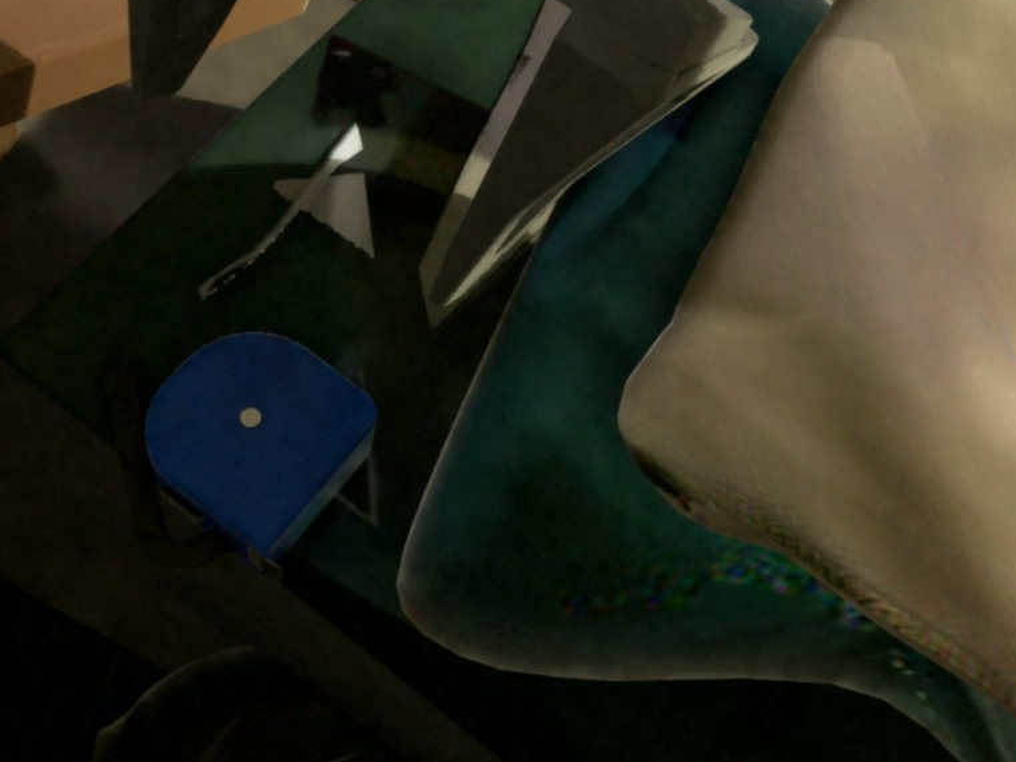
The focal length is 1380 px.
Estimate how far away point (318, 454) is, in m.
0.41
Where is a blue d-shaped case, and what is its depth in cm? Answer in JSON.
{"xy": [212, 459], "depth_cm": 40.8}
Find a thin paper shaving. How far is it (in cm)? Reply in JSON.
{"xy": [333, 160], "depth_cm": 48.7}
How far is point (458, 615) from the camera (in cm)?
31.1
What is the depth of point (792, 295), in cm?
23.7
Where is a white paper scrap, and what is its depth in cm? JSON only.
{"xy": [350, 207], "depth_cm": 48.2}
